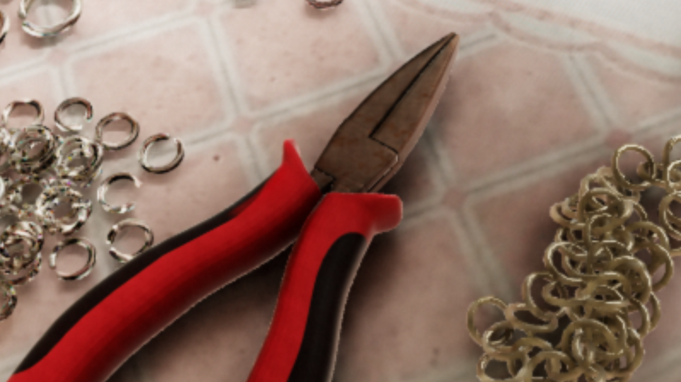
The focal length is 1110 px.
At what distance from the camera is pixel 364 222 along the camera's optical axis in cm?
21.4

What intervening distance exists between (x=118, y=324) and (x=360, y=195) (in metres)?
0.052

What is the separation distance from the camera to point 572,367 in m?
0.201

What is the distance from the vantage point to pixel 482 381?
0.202 m

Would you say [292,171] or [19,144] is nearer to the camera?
[292,171]

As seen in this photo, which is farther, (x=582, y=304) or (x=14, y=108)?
(x=14, y=108)

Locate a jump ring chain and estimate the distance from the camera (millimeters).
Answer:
(610, 224), 214 millimeters

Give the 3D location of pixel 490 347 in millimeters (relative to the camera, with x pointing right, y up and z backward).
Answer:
(28, -29, -206)

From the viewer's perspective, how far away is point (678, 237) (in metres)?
0.214

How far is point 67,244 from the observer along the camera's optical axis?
22.9 cm

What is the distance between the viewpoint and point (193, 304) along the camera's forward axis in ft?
0.709

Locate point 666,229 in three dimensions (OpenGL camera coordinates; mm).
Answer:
(62, -7, -215)

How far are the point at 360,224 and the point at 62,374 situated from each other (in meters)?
0.062

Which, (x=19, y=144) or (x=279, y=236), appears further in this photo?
(x=19, y=144)

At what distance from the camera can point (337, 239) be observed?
0.211m

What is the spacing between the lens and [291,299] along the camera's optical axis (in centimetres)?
20.5

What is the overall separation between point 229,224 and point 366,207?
0.027 meters

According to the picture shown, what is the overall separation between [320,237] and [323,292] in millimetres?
11
